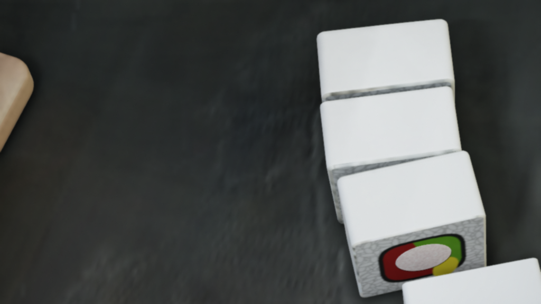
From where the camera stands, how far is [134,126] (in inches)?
23.91

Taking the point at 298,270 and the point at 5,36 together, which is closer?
the point at 298,270

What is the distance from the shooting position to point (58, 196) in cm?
59.8

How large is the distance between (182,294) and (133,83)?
0.244ft

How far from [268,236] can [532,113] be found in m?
0.087

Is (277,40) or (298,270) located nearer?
(298,270)

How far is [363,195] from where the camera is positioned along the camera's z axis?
545 millimetres

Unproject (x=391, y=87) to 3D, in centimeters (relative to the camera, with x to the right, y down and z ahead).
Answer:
(3.4, -1.8, 56.1)

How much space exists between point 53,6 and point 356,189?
5.45 inches

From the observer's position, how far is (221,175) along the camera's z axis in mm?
595

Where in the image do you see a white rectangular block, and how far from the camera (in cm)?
(399, 223), 53.9 cm

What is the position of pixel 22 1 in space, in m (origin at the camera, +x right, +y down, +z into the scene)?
(-0.079, -0.048, 0.635)

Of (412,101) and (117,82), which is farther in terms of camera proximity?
(117,82)

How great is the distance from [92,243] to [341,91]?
0.089 meters

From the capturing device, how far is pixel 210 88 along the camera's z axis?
2.003ft

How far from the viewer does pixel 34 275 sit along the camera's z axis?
58.6 centimetres

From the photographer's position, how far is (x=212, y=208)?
59.0 cm

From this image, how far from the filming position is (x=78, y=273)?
585mm
